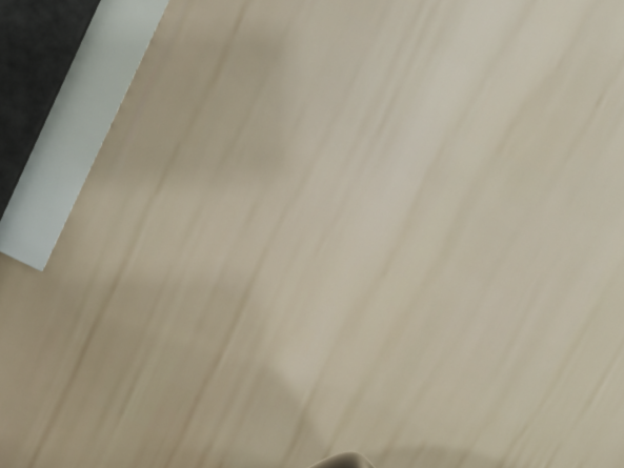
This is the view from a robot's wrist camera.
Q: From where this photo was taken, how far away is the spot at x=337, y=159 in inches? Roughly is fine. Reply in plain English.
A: From the lens, the spot at x=337, y=159 is about 9 in away.
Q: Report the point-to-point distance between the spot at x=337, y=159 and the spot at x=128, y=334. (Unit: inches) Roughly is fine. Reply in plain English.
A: Between the spot at x=337, y=159 and the spot at x=128, y=334, the distance is 2 in.
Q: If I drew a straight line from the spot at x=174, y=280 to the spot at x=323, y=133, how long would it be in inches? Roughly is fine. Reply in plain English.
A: Straight-line distance, the spot at x=174, y=280 to the spot at x=323, y=133: 2 in.
